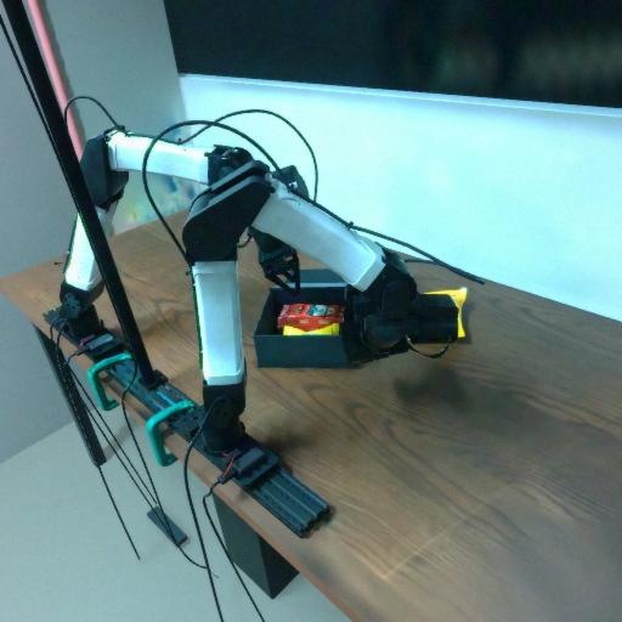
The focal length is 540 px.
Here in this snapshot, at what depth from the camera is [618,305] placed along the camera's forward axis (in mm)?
1161

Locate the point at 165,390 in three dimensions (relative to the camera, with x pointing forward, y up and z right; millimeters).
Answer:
(1011, -150, -274)

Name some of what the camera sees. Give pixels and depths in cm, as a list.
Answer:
- red biscuit packet [320,320]: 112.2 cm

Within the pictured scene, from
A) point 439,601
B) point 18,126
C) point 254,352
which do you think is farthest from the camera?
point 18,126

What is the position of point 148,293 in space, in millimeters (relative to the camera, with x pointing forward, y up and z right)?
(1387, 46, -420)

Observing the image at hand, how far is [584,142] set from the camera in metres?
1.070

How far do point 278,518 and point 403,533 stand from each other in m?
0.177

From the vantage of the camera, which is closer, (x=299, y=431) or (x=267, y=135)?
(x=299, y=431)

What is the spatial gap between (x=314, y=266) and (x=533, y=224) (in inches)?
21.64

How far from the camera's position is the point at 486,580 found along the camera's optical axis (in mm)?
671

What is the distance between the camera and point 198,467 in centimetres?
87.0

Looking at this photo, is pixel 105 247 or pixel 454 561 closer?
pixel 454 561

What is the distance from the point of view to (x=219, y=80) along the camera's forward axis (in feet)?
5.973

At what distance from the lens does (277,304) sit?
1202mm

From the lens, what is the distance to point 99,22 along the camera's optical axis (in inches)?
67.44

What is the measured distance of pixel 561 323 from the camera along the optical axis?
1.119 metres

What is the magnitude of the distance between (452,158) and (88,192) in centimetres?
85.8

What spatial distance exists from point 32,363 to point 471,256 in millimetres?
1541
